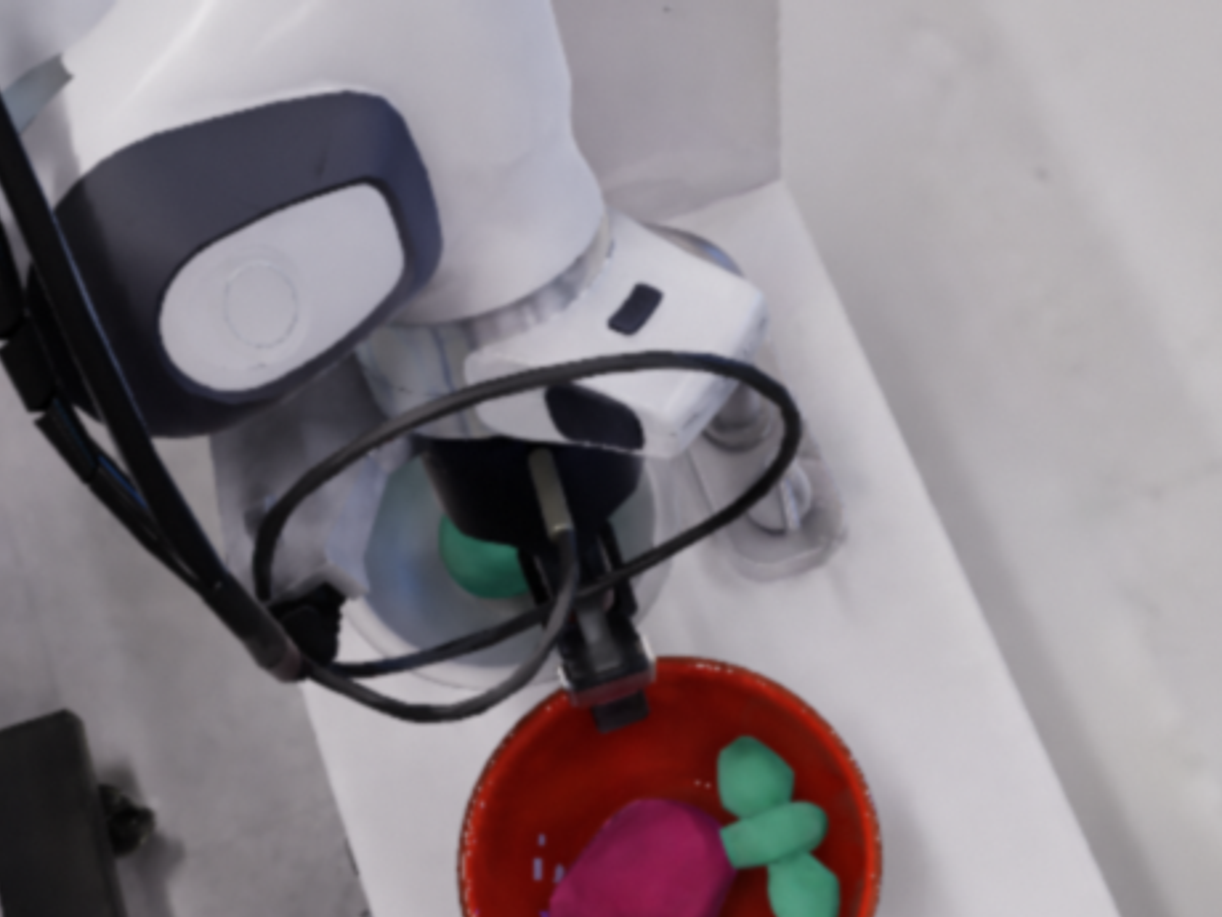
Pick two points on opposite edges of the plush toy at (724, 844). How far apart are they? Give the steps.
Real size ≈ 9.9 cm
Edges: (571, 862), (828, 833)
Size in the image = √((828 - 571)² + (862 - 833)²) = 259 px
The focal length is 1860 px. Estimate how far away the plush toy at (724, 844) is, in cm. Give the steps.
Depth = focal length × real size / size in the image = 1860 × 9.9 / 259 = 71.1 cm
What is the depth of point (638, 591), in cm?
85.2
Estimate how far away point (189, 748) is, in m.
1.281
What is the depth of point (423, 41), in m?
0.478
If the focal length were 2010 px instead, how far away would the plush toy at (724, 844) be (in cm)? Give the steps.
Depth = focal length × real size / size in the image = 2010 × 9.9 / 259 = 76.8 cm
